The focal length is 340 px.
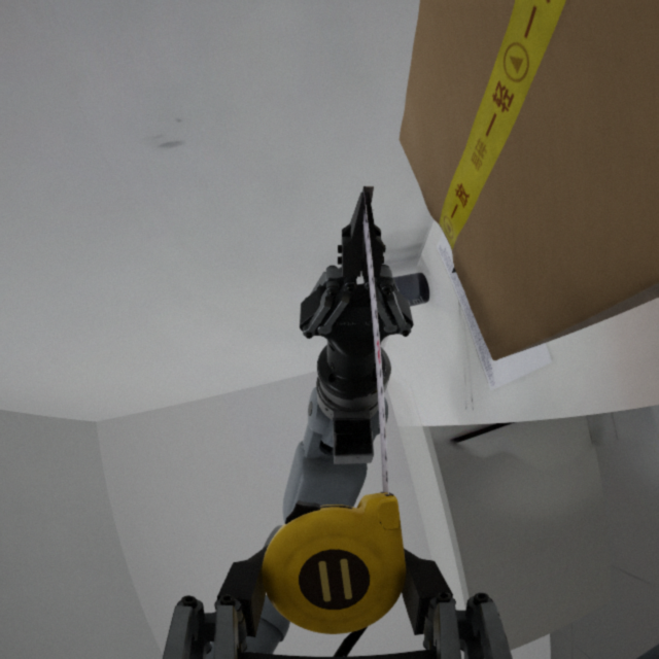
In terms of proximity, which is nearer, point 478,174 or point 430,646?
point 430,646

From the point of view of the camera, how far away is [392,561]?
0.12m

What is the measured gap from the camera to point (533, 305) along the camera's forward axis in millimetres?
113

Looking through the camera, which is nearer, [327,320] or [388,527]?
[388,527]

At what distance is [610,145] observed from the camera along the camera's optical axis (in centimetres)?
5.5

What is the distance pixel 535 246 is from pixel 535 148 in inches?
1.35

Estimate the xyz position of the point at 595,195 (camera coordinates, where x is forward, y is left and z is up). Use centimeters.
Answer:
(6.7, -7.1, 3.6)

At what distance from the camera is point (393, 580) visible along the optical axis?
0.371 ft

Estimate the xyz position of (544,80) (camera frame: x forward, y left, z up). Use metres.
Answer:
(0.065, -0.061, 0.070)

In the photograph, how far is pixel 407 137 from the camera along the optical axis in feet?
0.60

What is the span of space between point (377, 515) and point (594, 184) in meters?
0.14

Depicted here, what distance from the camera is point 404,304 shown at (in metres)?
0.27

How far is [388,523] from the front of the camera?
12.2cm

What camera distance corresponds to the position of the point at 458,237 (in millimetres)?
159

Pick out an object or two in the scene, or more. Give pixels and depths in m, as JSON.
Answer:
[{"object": "yellow tape measure", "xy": [314, 588], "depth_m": 0.111}]

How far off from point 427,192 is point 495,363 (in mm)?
429

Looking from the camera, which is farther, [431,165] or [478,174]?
[431,165]

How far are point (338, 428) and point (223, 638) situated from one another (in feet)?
0.89
